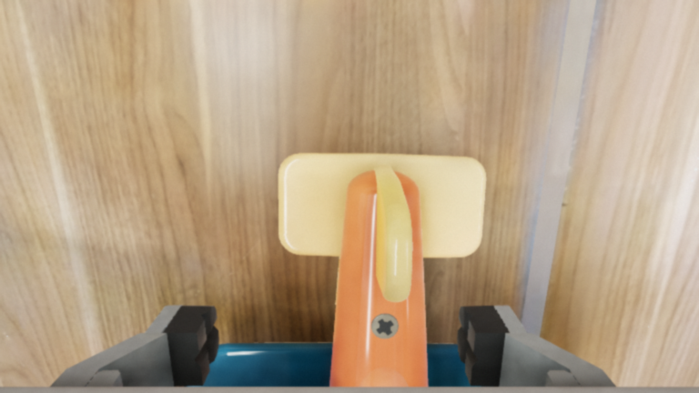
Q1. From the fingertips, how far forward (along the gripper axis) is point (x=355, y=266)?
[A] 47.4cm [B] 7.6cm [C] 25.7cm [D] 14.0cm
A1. [B]

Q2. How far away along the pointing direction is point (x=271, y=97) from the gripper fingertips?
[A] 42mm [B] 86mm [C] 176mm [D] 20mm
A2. [C]

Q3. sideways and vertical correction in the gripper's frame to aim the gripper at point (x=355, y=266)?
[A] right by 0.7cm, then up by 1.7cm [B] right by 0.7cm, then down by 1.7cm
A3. [B]

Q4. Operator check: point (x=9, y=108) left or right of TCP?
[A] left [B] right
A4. [A]

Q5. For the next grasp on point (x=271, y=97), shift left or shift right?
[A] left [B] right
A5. [A]

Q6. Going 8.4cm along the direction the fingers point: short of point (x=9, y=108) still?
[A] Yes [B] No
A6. [A]

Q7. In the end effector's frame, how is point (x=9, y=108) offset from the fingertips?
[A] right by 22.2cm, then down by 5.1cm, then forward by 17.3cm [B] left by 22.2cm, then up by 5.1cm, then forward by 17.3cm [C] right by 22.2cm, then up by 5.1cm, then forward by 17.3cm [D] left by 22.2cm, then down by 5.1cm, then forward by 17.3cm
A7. [B]

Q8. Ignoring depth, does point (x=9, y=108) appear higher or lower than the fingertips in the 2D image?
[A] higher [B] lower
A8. [A]

